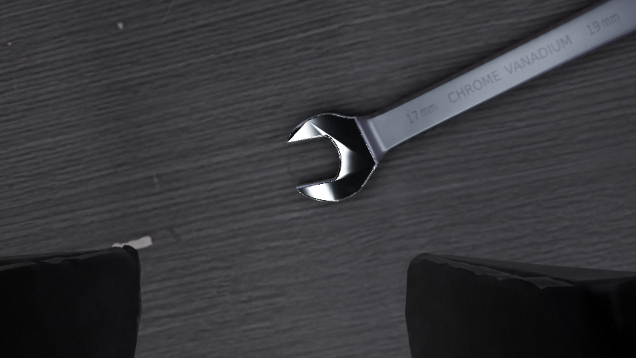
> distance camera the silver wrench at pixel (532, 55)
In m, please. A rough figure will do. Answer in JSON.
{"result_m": 0.26}
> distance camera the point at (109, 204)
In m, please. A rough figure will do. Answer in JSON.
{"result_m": 0.29}
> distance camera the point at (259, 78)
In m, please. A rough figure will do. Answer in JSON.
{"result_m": 0.28}
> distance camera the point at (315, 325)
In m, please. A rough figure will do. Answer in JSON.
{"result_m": 0.29}
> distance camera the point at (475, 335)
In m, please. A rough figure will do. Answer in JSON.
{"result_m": 0.07}
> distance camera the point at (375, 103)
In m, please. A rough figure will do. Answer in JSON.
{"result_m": 0.28}
